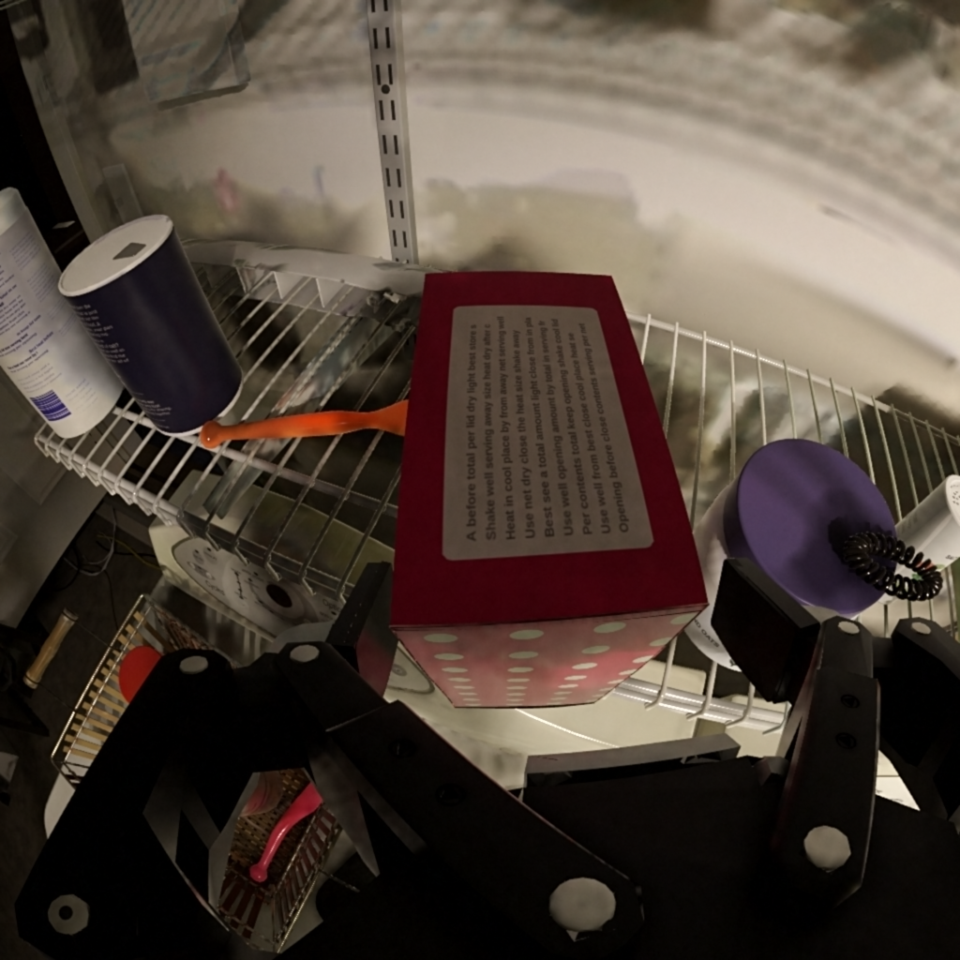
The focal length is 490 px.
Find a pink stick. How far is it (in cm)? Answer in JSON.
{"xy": [295, 811], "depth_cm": 40.5}
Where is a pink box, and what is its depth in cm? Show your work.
Location: (502, 478)
Edges: (399, 489), (680, 489)
Size in the image = 680 - 399 = 281 px
Physical size ≈ 6.5 cm
Depth = focal length * physical size / size in the image = 490 * 6.5 / 281 = 11.3 cm
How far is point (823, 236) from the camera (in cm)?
27.9
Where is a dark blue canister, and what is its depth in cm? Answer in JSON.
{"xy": [124, 305], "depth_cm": 21.2}
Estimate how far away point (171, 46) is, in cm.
26.2
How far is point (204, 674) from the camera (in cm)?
6.5
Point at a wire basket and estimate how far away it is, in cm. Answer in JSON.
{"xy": [272, 880], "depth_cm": 36.9}
